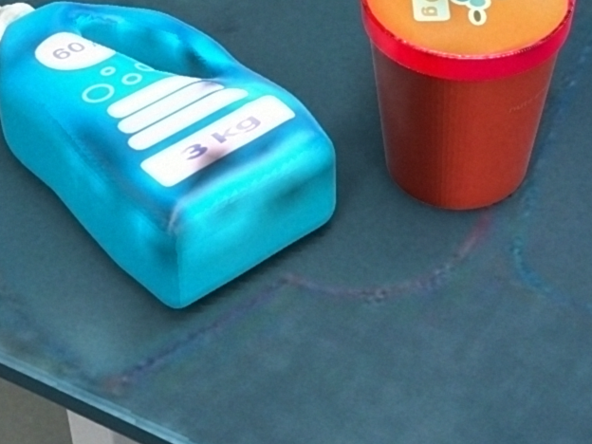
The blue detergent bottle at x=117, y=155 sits 35.3 inches from the camera.
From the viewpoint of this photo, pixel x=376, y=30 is 35.1 inches away.
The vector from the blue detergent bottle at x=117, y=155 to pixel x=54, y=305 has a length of 3.7 inches.
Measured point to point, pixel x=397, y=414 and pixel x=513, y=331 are 3.3 inches apart.
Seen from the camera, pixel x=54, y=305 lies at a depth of 36.4 inches.
